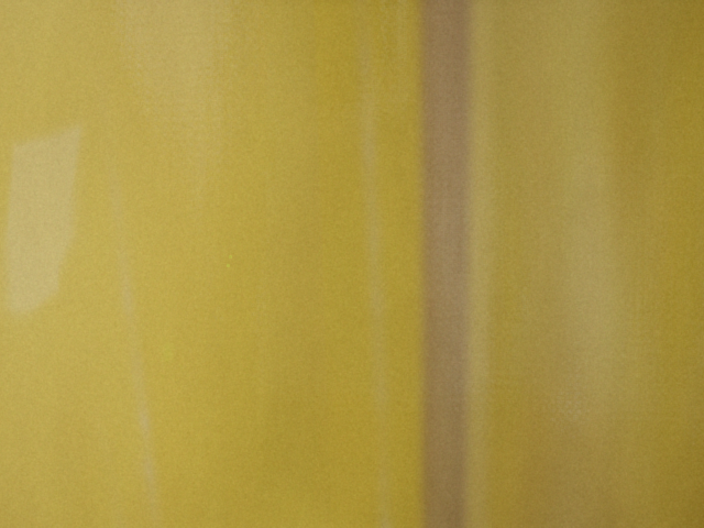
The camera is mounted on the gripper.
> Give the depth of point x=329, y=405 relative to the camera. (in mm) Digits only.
59
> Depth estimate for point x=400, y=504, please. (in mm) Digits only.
61
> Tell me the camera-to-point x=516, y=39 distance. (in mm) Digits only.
53
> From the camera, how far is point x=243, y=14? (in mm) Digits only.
52
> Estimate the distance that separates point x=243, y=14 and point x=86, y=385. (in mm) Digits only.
26
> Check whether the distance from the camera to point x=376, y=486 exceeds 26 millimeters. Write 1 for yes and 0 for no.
1
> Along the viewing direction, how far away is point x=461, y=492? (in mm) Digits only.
61
